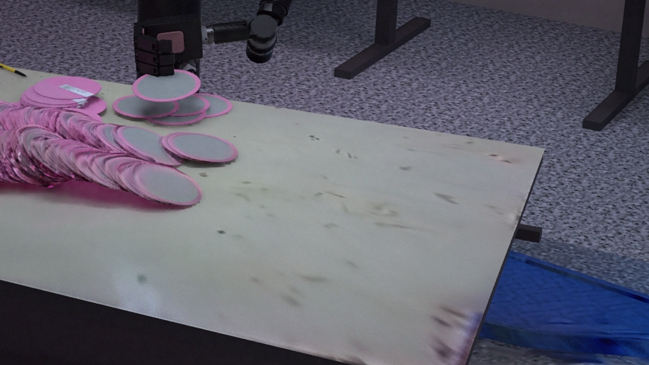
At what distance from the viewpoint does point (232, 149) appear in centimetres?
421.4

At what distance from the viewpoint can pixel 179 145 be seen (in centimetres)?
417.0

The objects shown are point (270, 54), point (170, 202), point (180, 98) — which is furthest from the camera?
point (270, 54)

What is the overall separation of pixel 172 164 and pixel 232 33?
517 mm

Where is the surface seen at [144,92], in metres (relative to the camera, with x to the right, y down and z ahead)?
(-0.429, -0.216, 4.348)

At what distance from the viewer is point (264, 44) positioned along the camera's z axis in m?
4.535

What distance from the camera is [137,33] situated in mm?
4411

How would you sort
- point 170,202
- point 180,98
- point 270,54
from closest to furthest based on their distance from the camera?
point 170,202 < point 180,98 < point 270,54

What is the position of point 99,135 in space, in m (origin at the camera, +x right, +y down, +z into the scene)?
(-0.506, -0.106, 4.083)

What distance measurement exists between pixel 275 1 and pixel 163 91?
428mm

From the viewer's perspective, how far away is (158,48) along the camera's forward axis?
438.1 cm

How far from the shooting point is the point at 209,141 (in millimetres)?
4229

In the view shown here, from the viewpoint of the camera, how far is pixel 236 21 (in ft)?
14.785

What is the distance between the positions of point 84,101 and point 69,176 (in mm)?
527

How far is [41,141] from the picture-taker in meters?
3.965

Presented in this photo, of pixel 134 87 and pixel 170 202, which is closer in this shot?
pixel 170 202

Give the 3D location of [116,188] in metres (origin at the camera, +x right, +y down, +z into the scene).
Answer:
(-0.444, 0.013, 3.889)

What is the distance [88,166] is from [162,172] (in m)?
0.171

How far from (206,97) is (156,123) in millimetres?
223

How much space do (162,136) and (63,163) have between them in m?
0.376

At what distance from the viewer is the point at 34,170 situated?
392.2cm

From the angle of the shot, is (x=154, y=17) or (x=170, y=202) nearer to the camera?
(x=170, y=202)
